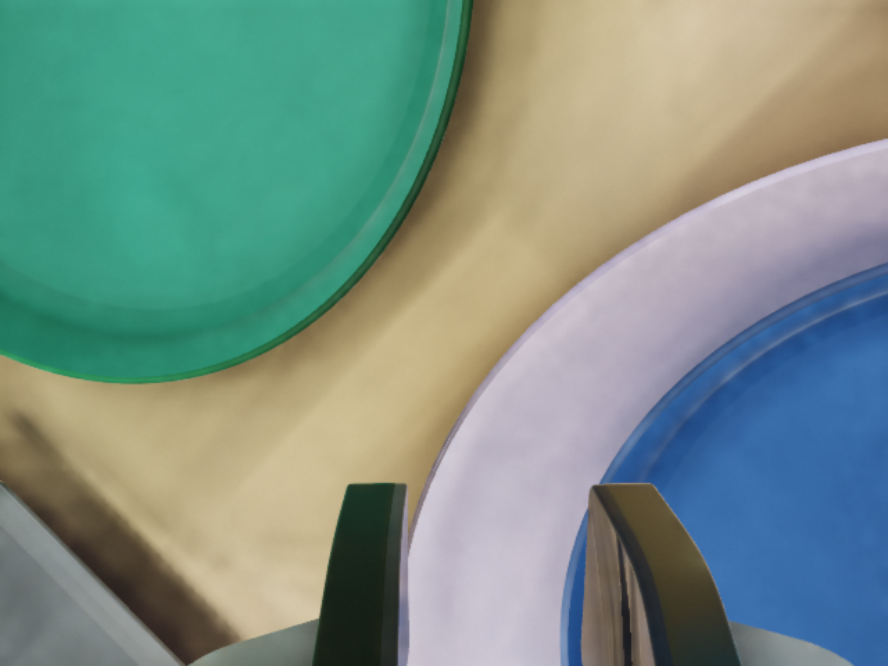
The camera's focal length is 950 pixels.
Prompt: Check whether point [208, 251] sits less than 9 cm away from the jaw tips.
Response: no

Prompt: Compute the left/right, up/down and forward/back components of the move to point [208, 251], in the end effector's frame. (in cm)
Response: left by 6.1 cm, up by 1.5 cm, forward by 12.0 cm

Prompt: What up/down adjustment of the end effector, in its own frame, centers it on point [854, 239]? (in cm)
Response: up by 2.7 cm

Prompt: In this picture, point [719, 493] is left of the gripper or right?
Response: right

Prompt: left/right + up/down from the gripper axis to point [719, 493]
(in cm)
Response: right by 5.1 cm, down by 3.0 cm

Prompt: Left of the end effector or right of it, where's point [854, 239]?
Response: right

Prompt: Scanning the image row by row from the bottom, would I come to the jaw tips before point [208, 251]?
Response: yes

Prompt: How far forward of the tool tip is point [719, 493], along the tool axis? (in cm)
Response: roughly 8.5 cm

